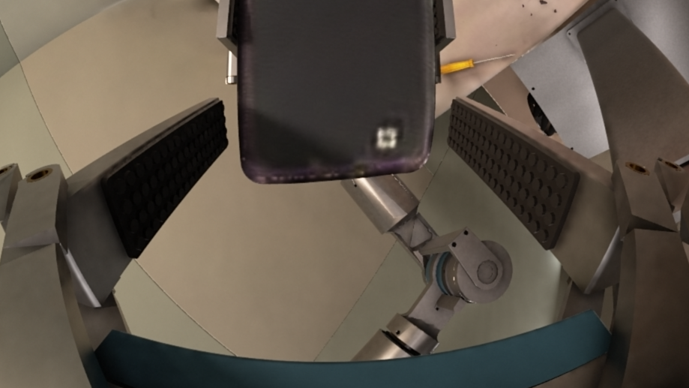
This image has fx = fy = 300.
Compute the distance along the gripper's forward axis from the finger tips to point (408, 231). Use millimetres.
=> 192
how much sideways and how much vertical for the gripper to target point (453, 236)
Use millimetres. Use signs: + is right and up.
=> (121, -152)
how far ahead of the gripper tips is point (453, 236) along its axis
Use millimetres.
=> 99
Whether point (408, 231) is to the gripper's right.
=> yes
Up or down, going by the wrist camera, to point the end effector at point (408, 231)?
=> down
